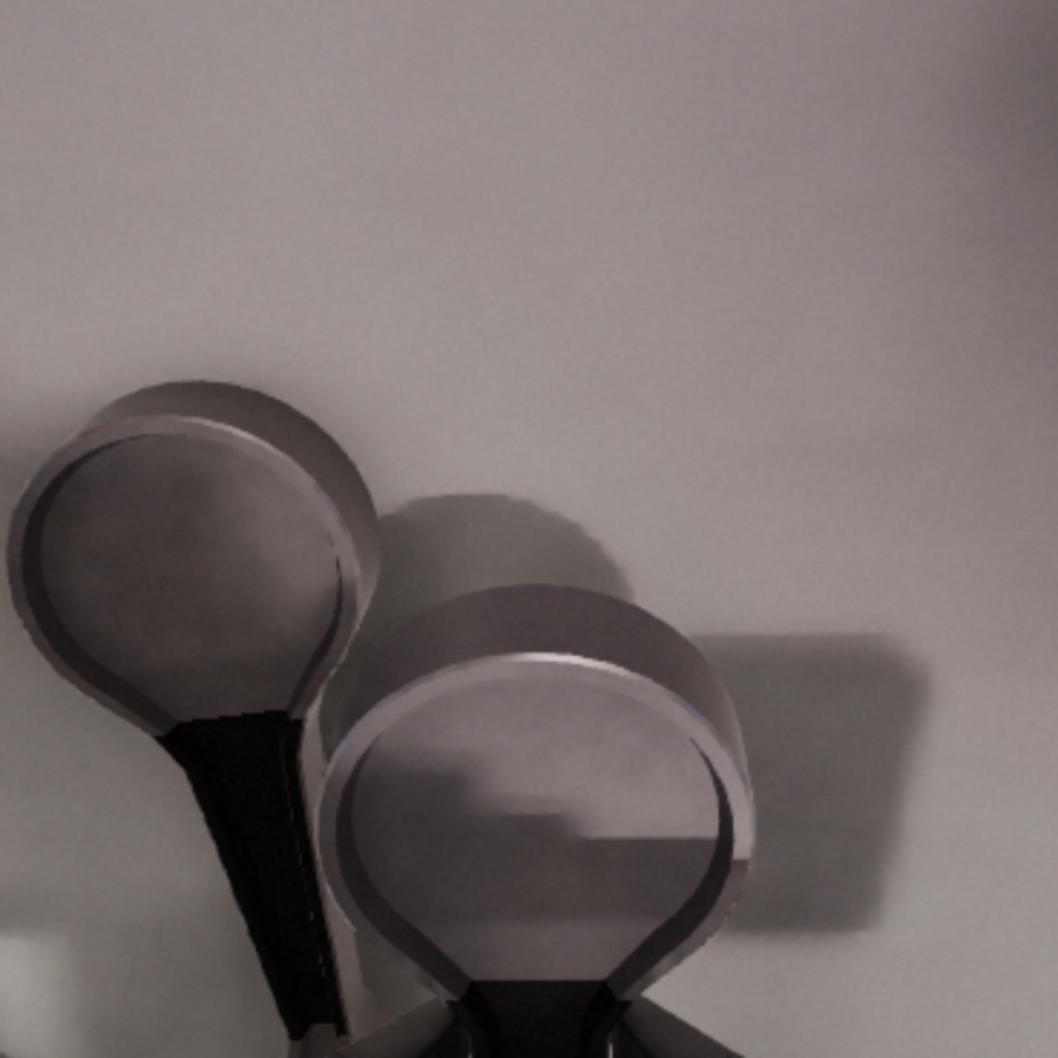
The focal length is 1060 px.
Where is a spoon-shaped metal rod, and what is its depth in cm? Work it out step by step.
Pixel: (596, 832)
Endpoints: (411, 977), (665, 621)
Apparent size = sqrt((665 - 411)**2 + (977 - 621)**2) = 437 px
True size ~ 5.8 cm
Distance = focal length * true size / apparent size = 1060 * 5.8 / 437 = 14.1 cm
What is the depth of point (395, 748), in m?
0.13
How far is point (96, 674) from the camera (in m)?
0.17
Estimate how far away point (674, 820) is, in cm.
13.3
